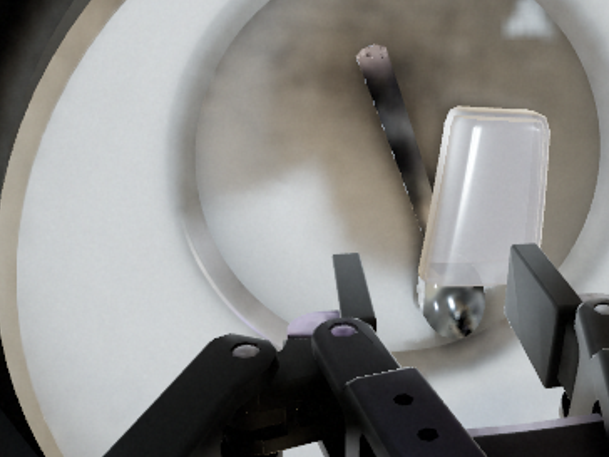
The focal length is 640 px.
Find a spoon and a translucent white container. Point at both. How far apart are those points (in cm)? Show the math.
Spoon: at (383, 76), depth ~ 26.7 cm
Translucent white container: at (499, 213), depth ~ 25.9 cm
Difference in the image plane ~ 7.5 cm
Depth difference = 26.7 - 25.9 = 0.8 cm
Straight-line distance = sqrt(difference in the image plane**2 + depth difference**2) = sqrt(7.5**2 + 0.8**2) = 7.5 cm
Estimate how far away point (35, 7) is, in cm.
13.1
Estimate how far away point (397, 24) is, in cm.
26.4
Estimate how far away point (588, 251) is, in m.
0.280
